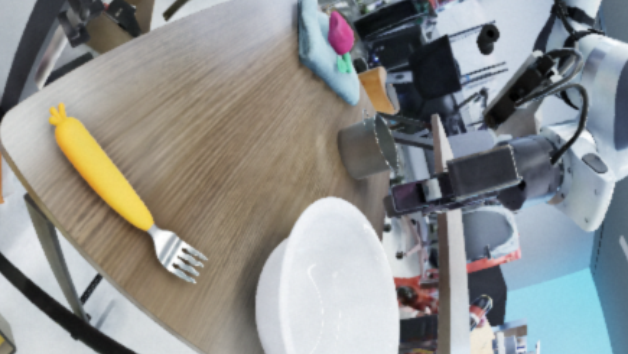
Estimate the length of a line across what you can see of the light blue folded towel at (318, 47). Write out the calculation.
True size ≈ 18.3 cm
Edge pixels: (297, 5), (344, 99)
Size in the image = √((344 - 297)² + (99 - 5)²) = 105 px
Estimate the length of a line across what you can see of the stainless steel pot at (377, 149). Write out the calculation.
True size ≈ 10.6 cm
Edge pixels: (362, 110), (370, 176)
Size in the image = √((370 - 362)² + (176 - 110)²) = 66 px
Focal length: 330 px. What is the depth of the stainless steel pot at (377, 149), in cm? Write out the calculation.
Distance = focal length · true size / size in the image = 330 · 10.6 / 66 = 53.0 cm
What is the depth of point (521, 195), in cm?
27.9
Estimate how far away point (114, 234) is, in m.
0.170
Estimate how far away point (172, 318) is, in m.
0.184
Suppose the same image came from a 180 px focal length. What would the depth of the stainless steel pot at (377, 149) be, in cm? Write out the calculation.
Distance = focal length · true size / size in the image = 180 · 10.6 / 66 = 28.9 cm
